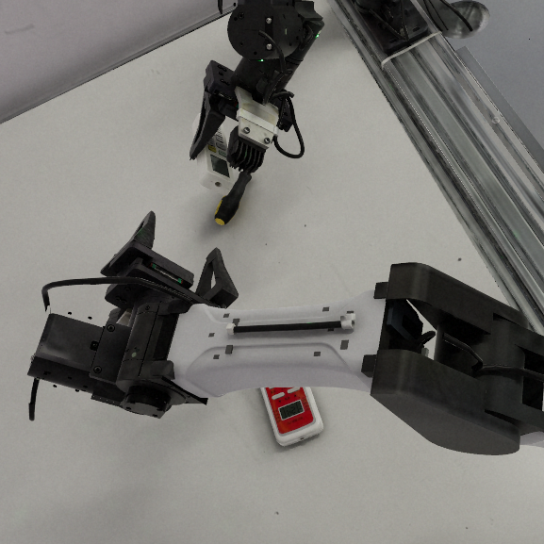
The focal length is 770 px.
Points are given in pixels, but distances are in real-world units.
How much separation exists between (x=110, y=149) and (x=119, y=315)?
440 mm

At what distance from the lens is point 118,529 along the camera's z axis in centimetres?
88.0

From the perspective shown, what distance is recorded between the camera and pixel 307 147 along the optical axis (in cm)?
106.4

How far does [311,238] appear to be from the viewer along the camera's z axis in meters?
0.99

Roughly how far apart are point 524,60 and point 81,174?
0.65 m

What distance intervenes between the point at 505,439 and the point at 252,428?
0.44m

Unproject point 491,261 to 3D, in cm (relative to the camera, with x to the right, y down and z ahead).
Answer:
(26.4, -1.2, 92.7)

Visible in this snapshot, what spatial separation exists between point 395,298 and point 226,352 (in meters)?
0.13

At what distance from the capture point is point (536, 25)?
1037 millimetres

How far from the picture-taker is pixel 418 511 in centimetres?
79.8

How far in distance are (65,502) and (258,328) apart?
0.50 m

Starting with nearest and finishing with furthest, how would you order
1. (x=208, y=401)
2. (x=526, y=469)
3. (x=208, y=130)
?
(x=526, y=469)
(x=208, y=130)
(x=208, y=401)

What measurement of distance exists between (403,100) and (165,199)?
14.08 inches

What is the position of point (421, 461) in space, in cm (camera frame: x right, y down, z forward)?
(16.0, 20.2, 82.1)

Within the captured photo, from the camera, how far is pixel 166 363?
58.0 cm

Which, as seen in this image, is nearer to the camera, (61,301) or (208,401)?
(208,401)

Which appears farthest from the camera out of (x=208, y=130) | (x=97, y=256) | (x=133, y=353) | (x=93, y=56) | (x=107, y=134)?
(x=93, y=56)

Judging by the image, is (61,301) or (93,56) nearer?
(61,301)

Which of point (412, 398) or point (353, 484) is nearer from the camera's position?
point (412, 398)

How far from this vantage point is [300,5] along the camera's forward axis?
2.601ft

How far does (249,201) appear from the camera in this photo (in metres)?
1.05

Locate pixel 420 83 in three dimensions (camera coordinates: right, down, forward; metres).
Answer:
(0.201, -0.255, 1.046)

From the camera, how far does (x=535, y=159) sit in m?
0.94
